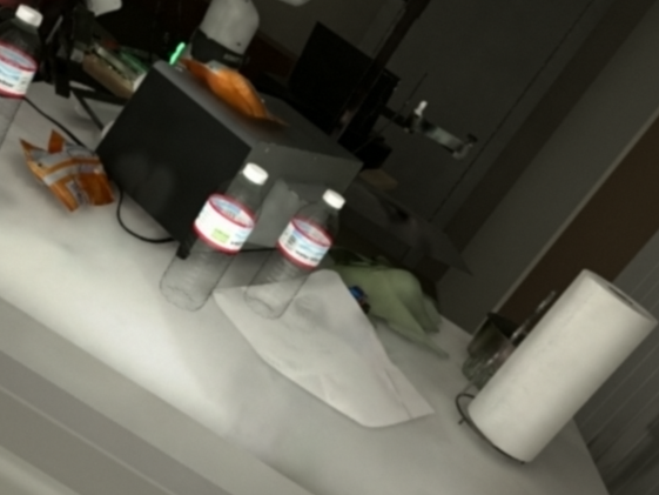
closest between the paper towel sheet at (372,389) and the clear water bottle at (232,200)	the clear water bottle
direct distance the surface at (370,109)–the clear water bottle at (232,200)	1.037 m
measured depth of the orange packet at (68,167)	0.867 m
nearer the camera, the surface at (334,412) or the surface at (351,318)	the surface at (334,412)
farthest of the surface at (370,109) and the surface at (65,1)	the surface at (370,109)
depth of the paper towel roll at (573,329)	0.956 m
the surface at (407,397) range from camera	0.989 m
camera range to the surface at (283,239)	0.917 m
